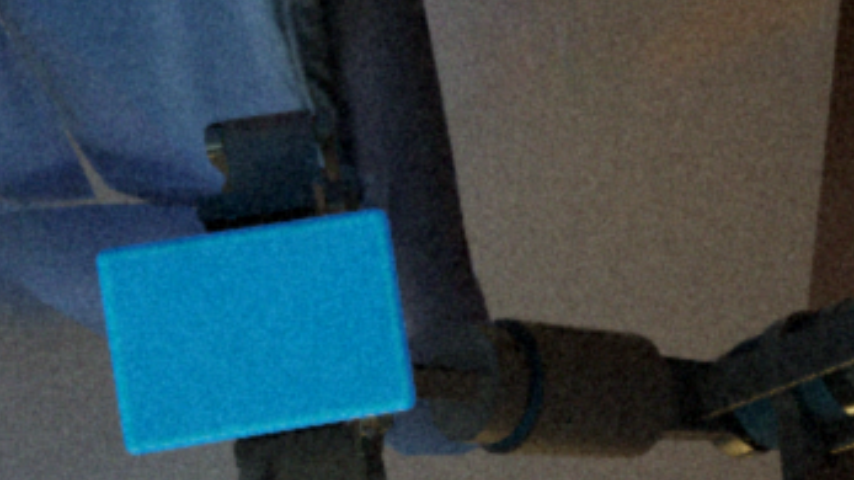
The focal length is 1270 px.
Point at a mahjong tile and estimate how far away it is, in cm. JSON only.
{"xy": [335, 321], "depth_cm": 22.0}
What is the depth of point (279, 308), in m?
0.219
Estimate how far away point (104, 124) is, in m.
0.922
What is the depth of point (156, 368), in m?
0.217
